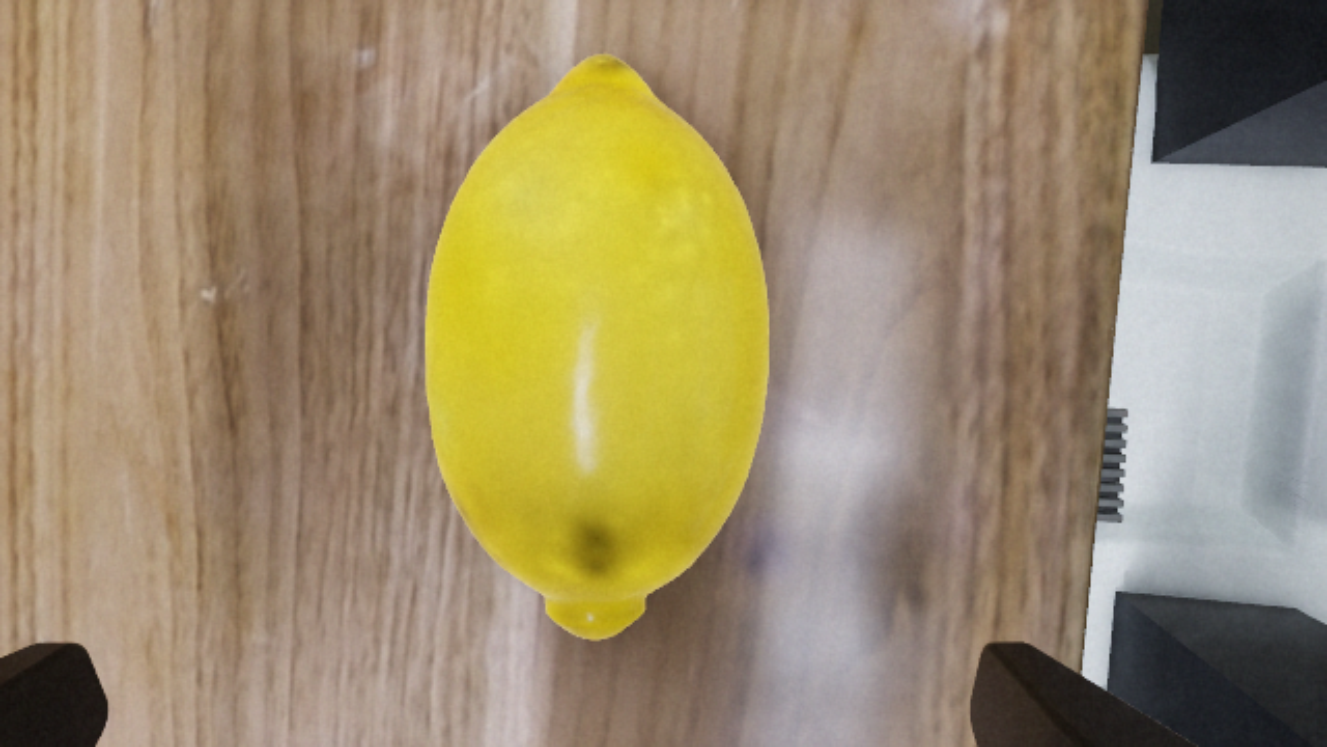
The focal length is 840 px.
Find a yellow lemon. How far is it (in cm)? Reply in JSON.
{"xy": [560, 422], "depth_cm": 11.6}
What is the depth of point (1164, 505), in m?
0.734
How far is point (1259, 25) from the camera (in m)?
0.542
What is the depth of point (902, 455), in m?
0.166
